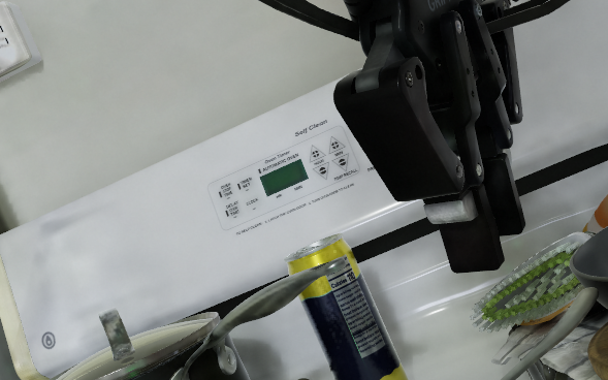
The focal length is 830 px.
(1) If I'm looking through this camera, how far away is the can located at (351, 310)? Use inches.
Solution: 26.3
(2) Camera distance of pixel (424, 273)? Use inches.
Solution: 32.1
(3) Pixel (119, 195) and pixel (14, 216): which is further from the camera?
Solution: pixel (14, 216)
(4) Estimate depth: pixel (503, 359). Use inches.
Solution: 23.5
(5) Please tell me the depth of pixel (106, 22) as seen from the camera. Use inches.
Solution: 41.0
